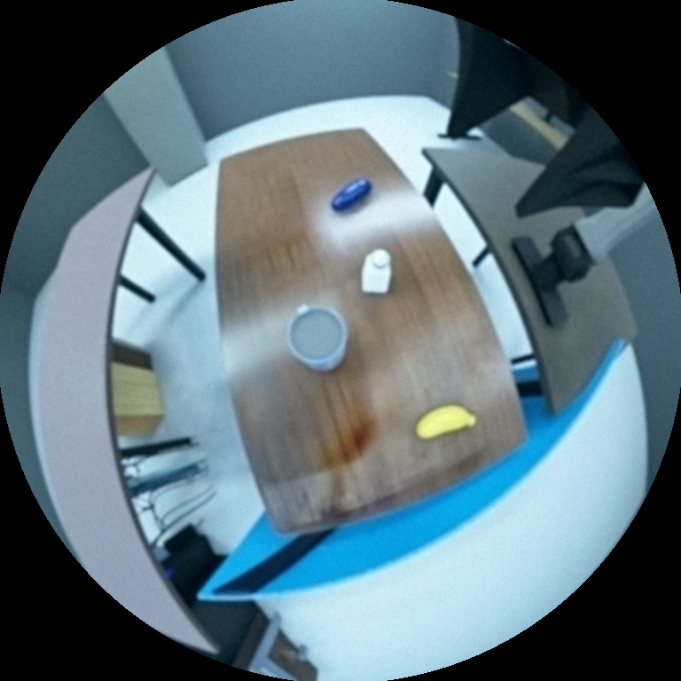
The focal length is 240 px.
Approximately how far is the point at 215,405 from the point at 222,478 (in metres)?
0.386

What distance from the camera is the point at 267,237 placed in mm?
403

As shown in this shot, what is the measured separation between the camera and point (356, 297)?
0.371m

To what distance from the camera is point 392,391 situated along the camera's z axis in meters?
0.336

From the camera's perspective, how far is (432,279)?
378mm

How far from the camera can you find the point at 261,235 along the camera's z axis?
0.405m

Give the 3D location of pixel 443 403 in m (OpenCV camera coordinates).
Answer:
(0.158, 0.097, 0.330)

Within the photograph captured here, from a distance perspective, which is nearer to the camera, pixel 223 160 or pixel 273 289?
pixel 273 289

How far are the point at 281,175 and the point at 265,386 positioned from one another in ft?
1.540

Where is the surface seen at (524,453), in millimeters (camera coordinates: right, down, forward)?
(335, 206, 304)

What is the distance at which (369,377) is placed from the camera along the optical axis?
34.2 cm

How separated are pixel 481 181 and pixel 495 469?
0.652m

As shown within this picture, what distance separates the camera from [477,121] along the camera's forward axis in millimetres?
91

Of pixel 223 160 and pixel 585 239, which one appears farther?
pixel 223 160

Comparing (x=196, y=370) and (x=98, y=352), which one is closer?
(x=98, y=352)

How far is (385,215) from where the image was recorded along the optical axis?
0.412 m

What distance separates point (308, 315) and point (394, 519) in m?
0.395

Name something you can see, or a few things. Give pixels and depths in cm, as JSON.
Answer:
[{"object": "soup can", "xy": [320, 337], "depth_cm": 27.5}, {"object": "white salt shaker", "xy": [377, 262], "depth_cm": 30.5}, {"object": "yellow banana", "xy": [428, 427], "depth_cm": 29.6}]
